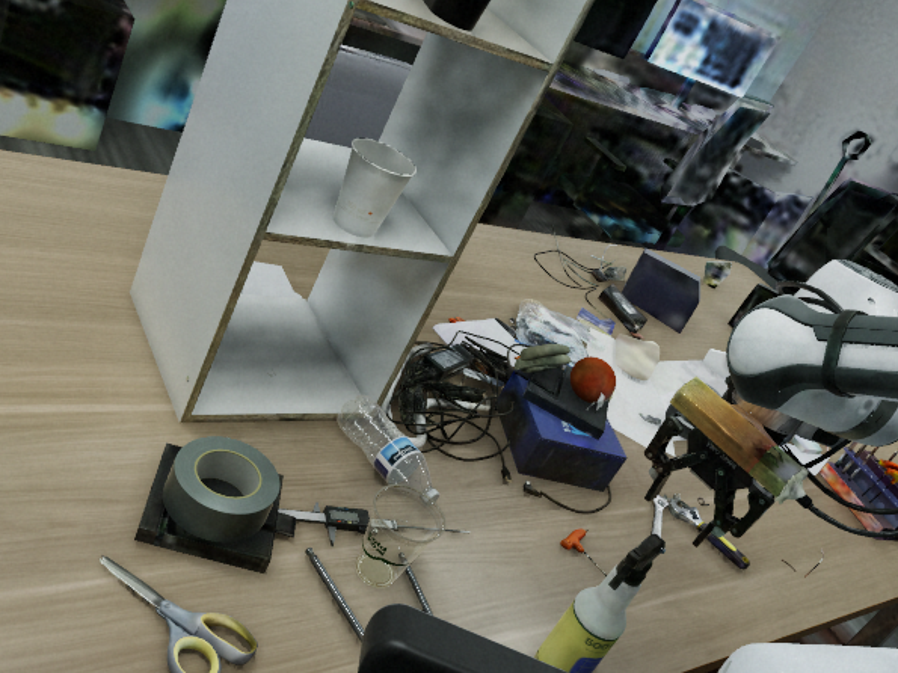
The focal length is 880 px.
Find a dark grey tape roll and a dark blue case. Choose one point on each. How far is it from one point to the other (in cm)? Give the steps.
Dark grey tape roll: at (246, 476), depth ≈ 109.4 cm
Dark blue case: at (676, 301), depth ≈ 225.3 cm
Offset in the image plane ≈ 82.8 cm
Depth offset = 225.3 − 109.4 = 115.9 cm
Distance = √(offset in the image plane² + depth offset²) = √(82.8² + 115.9²) = 142.4 cm
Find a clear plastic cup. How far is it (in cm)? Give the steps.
Position in the image: (399, 539)
Edges: (356, 564), (428, 494)
Span in the image = √((428 − 356)² + (564 − 494)²) = 100 px
Real span ≈ 12.5 cm
Distance = focal length × real span / span in the image = 880 × 12.5 / 100 = 110.0 cm
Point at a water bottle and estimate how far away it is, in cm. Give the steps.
Position in the image: (372, 439)
Edges: (369, 462), (402, 434)
Span in the image = √((402 − 369)² + (462 − 434)²) = 43 px
Real span ≈ 6.3 cm
Distance = focal length × real span / span in the image = 880 × 6.3 / 43 = 128.9 cm
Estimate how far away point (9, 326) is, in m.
1.19
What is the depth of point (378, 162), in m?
1.18
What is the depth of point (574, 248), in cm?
243.8
